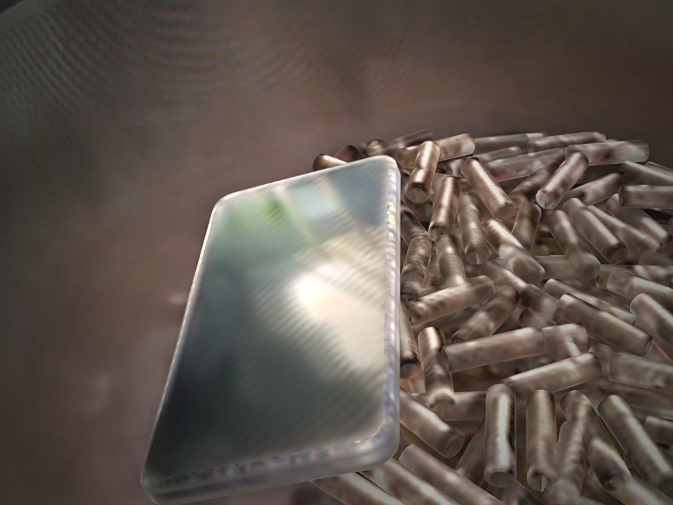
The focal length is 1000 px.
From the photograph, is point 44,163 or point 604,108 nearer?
point 44,163

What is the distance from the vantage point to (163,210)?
376 mm

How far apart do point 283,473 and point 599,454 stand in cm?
8.8

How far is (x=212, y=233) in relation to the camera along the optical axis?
358 mm

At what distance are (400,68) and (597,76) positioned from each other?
0.082m

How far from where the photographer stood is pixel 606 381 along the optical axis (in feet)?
1.028

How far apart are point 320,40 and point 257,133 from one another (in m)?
0.047

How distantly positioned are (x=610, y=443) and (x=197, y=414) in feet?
0.380

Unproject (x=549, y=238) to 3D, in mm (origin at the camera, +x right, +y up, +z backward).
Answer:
(79, 5, -370)

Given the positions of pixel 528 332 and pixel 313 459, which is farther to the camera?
pixel 528 332

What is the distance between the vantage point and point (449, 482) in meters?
0.271

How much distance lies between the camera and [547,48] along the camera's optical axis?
1.367 feet

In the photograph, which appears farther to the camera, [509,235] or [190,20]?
[190,20]

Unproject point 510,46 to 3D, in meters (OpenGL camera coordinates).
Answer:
(0.073, 0.086, -0.419)

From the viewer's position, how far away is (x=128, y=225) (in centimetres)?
36.5

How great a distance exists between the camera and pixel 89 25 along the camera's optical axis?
35.7 centimetres

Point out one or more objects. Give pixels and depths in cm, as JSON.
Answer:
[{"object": "metal casing", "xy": [619, 373], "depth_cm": 29.6}, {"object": "tablet", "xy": [250, 363], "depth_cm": 29.2}]

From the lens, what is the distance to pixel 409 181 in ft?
1.237
